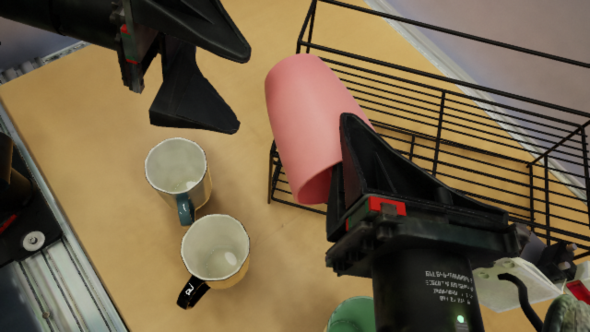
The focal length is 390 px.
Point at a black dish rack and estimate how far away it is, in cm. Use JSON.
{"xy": [584, 150], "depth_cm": 55.1}
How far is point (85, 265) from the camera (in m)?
0.566
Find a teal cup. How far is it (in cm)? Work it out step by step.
Location: (167, 171)
Edge pixels: (158, 143), (204, 203)
Apparent size = √((204 − 158)² + (203 − 143)²) = 76 px
True size ≈ 11.0 cm
Depth = focal length × true size / apparent size = 390 × 11.0 / 76 = 56.4 cm
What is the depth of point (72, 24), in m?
0.301
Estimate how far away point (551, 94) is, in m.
0.667
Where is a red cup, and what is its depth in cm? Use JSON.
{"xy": [292, 82], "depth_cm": 29.1}
